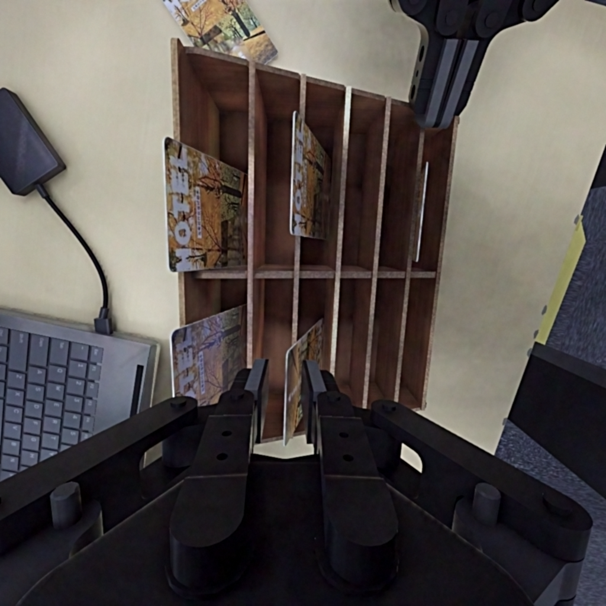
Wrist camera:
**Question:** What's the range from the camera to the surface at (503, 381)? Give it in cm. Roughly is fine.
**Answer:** 31 centimetres

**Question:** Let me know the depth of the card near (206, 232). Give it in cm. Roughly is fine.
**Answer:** 15 centimetres

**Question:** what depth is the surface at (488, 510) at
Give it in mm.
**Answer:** 70 millimetres

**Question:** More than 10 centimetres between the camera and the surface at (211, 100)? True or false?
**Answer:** True

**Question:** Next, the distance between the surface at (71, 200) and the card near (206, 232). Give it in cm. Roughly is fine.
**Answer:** 20 centimetres

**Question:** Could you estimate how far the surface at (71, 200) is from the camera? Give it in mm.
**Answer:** 276 millimetres

